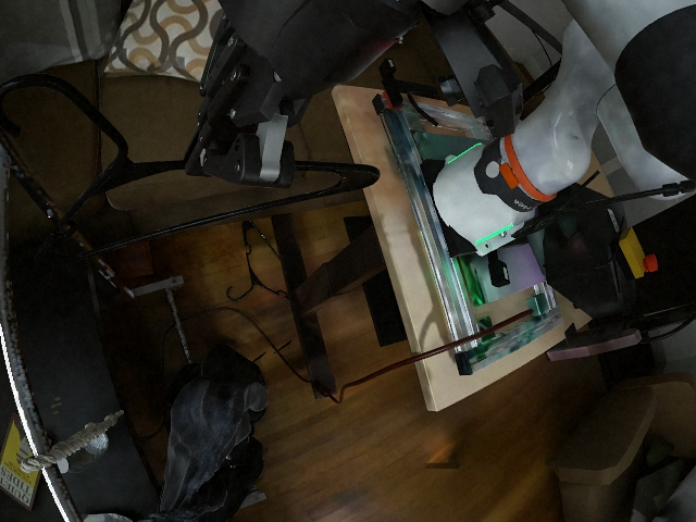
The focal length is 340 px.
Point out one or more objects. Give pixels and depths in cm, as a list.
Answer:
- emergency stop box (631, 250): 54.7 cm
- dark cloth (238, 397): 37.3 cm
- black hanger (371, 174): 30.8 cm

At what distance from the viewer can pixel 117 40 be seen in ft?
2.052

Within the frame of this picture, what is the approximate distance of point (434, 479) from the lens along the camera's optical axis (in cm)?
119.2

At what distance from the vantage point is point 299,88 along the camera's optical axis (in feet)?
0.412

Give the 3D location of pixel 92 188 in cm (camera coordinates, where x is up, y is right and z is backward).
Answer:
(5.2, -18.3, -19.5)

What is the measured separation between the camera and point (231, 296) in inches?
43.86

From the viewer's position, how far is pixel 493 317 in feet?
1.906

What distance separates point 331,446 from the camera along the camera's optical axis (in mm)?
1087

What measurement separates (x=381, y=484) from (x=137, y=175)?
130.8cm

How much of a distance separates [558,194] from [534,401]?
4.656ft

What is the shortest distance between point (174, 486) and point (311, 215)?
1.086 metres

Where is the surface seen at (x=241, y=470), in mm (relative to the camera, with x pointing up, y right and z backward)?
(-621, -315, -853)

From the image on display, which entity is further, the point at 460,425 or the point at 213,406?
the point at 460,425

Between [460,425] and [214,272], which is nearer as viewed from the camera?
[214,272]

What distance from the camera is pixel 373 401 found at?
47.29 inches

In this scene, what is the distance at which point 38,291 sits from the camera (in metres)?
0.502

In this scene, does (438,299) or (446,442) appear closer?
(438,299)

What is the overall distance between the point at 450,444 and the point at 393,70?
1.381m
